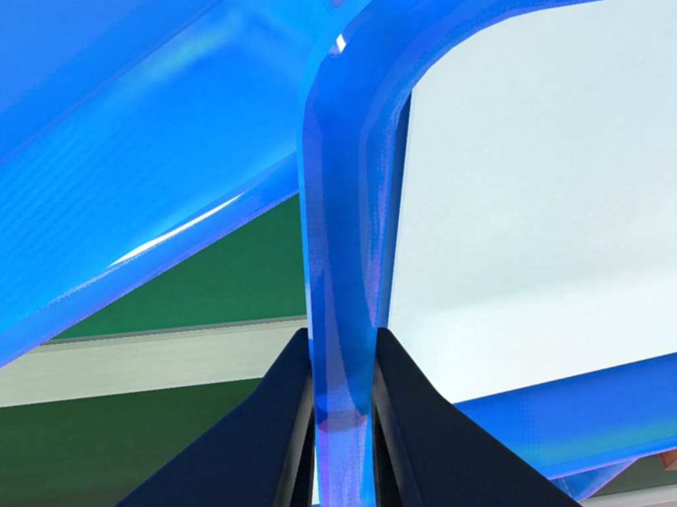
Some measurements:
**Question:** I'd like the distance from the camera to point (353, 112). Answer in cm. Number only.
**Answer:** 7.5

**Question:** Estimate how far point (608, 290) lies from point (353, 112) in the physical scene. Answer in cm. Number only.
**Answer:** 11.4

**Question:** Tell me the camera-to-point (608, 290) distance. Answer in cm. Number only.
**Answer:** 17.0

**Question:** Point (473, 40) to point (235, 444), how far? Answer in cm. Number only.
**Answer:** 6.0

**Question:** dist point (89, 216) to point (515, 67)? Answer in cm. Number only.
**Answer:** 8.8

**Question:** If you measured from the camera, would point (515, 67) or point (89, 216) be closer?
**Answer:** point (515, 67)

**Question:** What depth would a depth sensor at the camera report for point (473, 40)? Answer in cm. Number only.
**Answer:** 9.9

